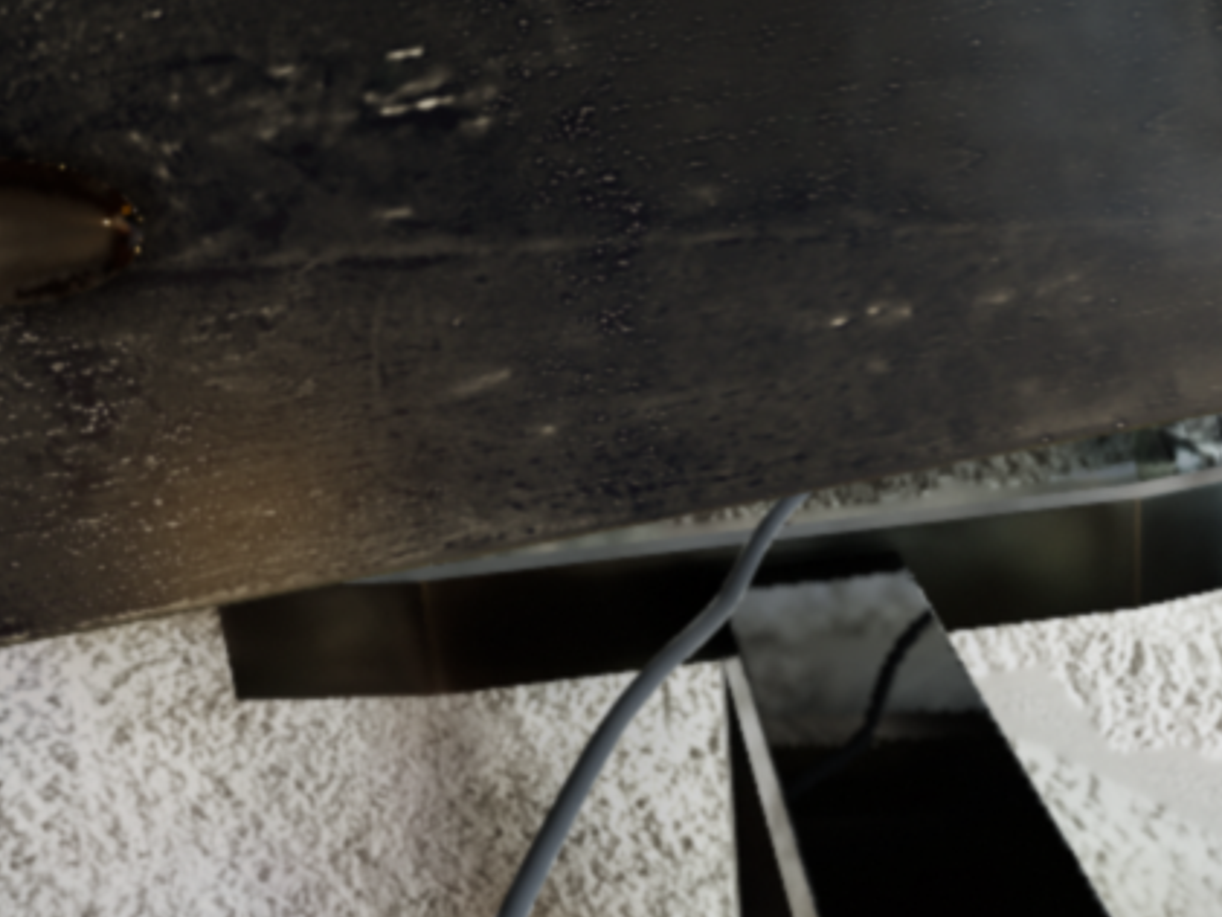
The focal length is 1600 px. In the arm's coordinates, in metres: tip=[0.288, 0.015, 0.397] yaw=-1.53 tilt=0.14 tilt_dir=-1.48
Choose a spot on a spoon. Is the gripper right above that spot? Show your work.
Spoon: at (21, 221)
Where the gripper would land: (527, 107)
Gap right in the image ≈ -0.154 m
Gap up in the image ≈ -0.031 m
Image right, in the arm's axes = (cos(yaw), sin(yaw)) = (cos(-1.53), sin(-1.53)) = (0.041, -0.999)
Image up, in the arm's axes = (-sin(yaw), cos(yaw)) = (0.999, 0.041)
Move = gap right · image right + gap up · image up = -0.154 · (0.041, -0.999) + (-0.031) · (0.999, 0.041) = (-0.037, 0.153) m
New position = tip + move = (0.288, 0.015) + (-0.037, 0.153) = (0.251, 0.168) m
Length of the move = √((-0.037)² + 0.153²) = 0.157 m
Lined up (within 0.02 m)? 0.157 ≥ 0.02, so no
